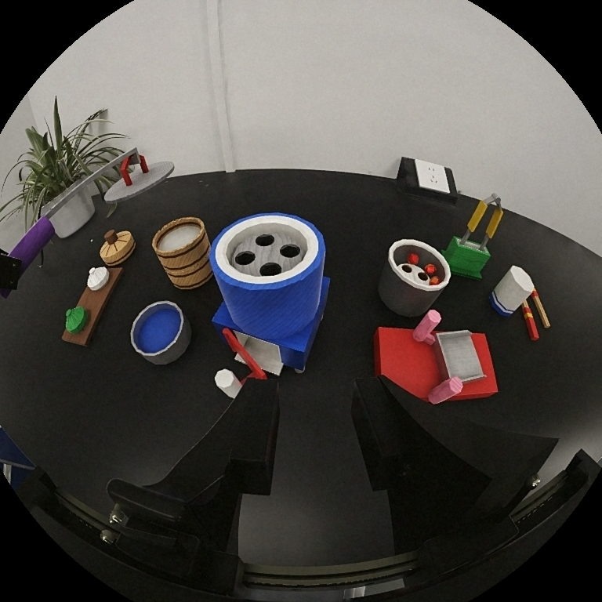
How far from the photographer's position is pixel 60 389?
199mm

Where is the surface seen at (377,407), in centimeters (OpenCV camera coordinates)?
(2.6, 3.6, 7.3)

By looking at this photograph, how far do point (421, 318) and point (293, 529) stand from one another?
0.933 ft

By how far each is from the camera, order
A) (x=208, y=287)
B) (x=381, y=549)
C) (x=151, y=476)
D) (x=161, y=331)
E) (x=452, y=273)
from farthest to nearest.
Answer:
1. (x=452, y=273)
2. (x=208, y=287)
3. (x=161, y=331)
4. (x=151, y=476)
5. (x=381, y=549)

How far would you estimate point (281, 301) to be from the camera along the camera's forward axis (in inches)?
6.05

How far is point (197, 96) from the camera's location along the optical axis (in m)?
0.377

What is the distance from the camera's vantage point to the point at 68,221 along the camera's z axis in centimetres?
39.0

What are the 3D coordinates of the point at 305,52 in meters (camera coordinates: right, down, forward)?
(0.009, -0.521, 0.300)

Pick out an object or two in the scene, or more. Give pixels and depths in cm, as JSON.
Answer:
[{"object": "bucket", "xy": [415, 300], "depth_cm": 25.6}, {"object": "ash pan", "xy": [453, 357], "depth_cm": 22.3}, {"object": "chopstick pot", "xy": [500, 300], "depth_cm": 27.8}, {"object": "stove", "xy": [269, 310], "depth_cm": 16.1}, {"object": "hook", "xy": [41, 238], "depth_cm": 9.1}, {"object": "water pot", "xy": [159, 346], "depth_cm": 23.3}]

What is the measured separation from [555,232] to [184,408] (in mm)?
1210

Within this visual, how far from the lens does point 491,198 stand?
24.0cm

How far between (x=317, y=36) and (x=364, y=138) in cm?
27.6

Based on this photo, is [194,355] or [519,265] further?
[519,265]

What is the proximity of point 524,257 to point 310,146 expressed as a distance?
1.947ft

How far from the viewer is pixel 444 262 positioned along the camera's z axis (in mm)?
261

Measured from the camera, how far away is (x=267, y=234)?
187mm

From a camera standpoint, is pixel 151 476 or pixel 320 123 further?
pixel 320 123

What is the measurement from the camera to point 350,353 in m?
0.256
